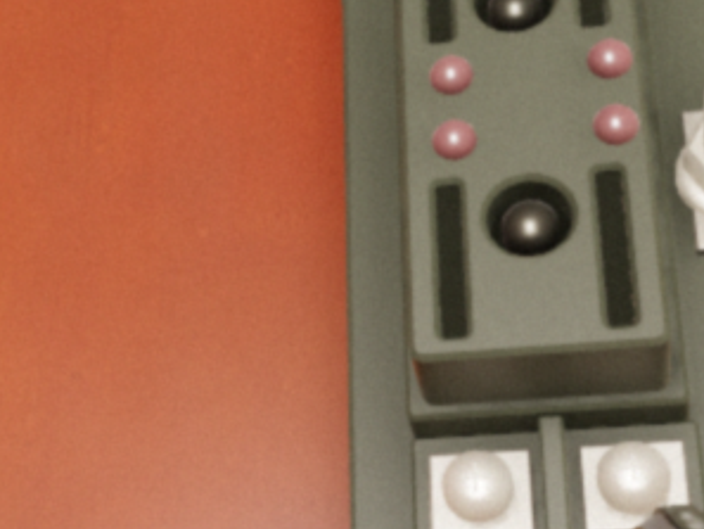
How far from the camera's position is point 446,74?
0.190 m

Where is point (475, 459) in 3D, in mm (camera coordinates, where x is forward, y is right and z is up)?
(183, 12, -19)

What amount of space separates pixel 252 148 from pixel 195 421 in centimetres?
3.7

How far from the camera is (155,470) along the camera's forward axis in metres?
0.206

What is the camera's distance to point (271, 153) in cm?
22.3

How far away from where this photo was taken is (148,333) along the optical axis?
8.43 inches

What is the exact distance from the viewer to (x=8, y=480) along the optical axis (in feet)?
0.682

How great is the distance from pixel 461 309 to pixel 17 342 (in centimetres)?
6.3

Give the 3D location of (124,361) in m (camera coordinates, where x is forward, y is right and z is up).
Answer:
(0.213, -0.027, -0.012)

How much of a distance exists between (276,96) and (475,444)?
0.194ft

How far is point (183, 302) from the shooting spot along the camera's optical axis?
0.215 meters

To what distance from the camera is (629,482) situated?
179 mm

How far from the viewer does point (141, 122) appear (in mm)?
228

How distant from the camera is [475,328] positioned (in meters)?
0.178

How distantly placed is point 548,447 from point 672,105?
0.048m

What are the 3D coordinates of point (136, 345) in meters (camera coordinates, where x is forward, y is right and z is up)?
(0.213, -0.026, -0.010)
